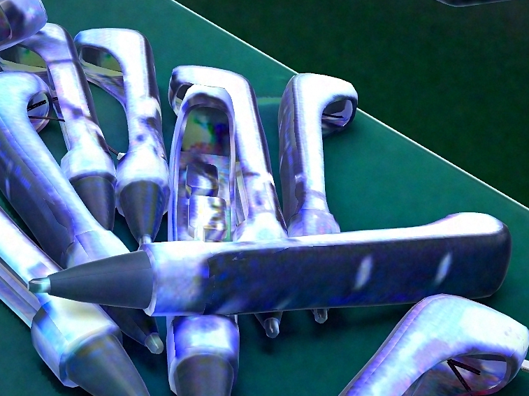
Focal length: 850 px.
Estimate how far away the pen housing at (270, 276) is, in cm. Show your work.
Physical span: about 2.3 cm
Opposite edges: (267, 239), (273, 311)
Span in the image = sqrt((273 - 267)^2 + (311 - 239)^2) = 72 px
Distance from the camera = focal length * physical span / span in the image = 850 * 2.3 / 72 = 27.2 cm
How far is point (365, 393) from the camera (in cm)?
23.3
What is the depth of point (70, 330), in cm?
24.3
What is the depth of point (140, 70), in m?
0.391
